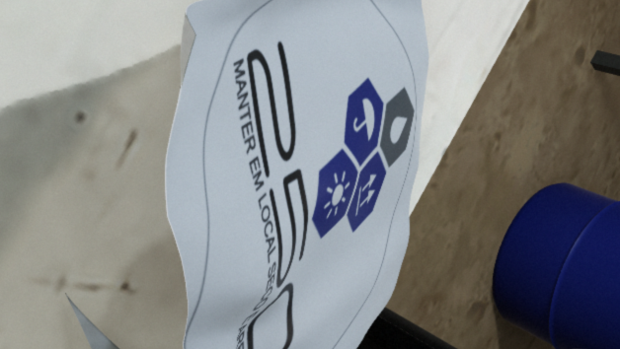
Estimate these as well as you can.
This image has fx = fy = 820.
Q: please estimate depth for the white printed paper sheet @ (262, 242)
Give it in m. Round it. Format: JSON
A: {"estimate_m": 0.19}
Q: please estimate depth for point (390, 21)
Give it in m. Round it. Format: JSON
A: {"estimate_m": 0.24}
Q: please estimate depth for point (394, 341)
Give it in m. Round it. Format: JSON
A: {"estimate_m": 0.62}
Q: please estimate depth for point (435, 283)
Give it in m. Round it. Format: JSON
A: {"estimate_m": 2.05}
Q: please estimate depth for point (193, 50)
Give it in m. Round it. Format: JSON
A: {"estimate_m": 0.16}
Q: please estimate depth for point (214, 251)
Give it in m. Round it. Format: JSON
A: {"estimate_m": 0.17}
